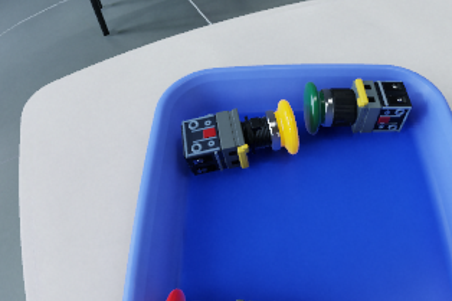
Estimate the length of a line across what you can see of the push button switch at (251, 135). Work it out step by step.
True span ≈ 7.6 cm
Opposite edges: (183, 149), (296, 127)
Span in the image = √((296 − 183)² + (149 − 127)²) = 115 px
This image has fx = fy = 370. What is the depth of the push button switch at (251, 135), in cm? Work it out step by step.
Distance = focal length × true span / span in the image = 370 × 7.6 / 115 = 24.5 cm
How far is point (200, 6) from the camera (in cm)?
174.6
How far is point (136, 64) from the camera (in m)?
0.347
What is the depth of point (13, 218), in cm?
115.3
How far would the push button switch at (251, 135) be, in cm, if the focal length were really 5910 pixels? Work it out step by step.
Distance = focal length × true span / span in the image = 5910 × 7.6 / 115 = 390.6 cm
